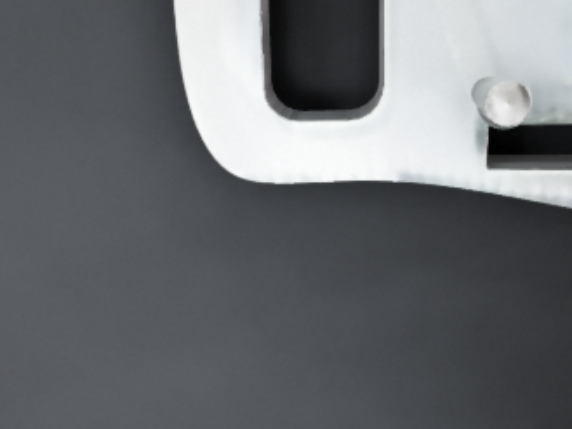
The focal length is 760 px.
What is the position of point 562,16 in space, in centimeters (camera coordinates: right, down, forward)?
(6.4, -4.6, 17.3)

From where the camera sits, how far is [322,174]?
186 millimetres

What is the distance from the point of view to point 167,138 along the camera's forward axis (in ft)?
0.681

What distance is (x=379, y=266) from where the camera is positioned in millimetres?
212

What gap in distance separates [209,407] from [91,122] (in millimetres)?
89

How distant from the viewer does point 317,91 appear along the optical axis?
0.661 feet

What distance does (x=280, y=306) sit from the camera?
21.7 cm

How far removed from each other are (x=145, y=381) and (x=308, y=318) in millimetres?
52

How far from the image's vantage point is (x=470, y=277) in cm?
21.1

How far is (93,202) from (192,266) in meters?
0.032

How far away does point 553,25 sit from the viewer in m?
0.174

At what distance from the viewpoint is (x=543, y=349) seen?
0.215 metres

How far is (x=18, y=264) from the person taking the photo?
8.64 inches

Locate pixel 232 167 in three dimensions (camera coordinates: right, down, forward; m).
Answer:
(-0.013, -0.011, 0.188)

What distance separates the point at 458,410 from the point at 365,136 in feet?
0.302

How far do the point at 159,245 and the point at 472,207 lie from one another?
0.287 ft

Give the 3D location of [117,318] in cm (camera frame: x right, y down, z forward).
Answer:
(-4.8, 3.0, 22.1)

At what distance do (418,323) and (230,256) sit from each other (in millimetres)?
57
